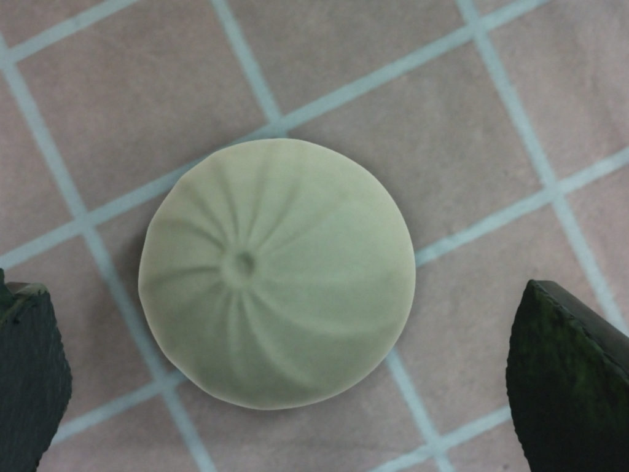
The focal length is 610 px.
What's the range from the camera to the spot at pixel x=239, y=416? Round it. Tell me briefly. Roughly 5 inches.
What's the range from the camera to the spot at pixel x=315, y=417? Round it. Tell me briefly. Roughly 5 inches.
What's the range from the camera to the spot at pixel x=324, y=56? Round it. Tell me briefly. Roughly 5 inches.
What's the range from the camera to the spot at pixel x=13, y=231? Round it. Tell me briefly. Roughly 5 inches.
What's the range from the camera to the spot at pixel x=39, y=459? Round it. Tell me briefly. Roughly 4 inches.
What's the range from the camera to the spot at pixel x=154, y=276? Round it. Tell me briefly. Roughly 4 inches.
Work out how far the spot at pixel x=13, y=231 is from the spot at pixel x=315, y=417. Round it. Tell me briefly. 3 inches
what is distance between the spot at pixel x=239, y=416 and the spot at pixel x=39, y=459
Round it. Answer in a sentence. It's about 2 inches.
